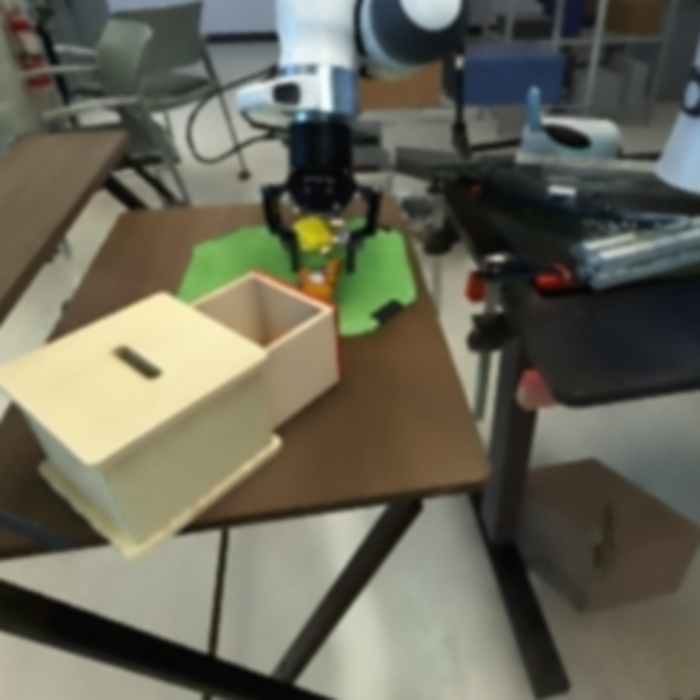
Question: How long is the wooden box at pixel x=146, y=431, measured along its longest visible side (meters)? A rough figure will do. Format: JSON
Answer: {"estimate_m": 0.28}

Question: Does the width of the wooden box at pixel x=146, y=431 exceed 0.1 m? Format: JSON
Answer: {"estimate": true}

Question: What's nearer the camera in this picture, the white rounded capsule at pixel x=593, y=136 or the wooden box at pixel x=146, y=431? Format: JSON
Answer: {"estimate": "wooden box"}

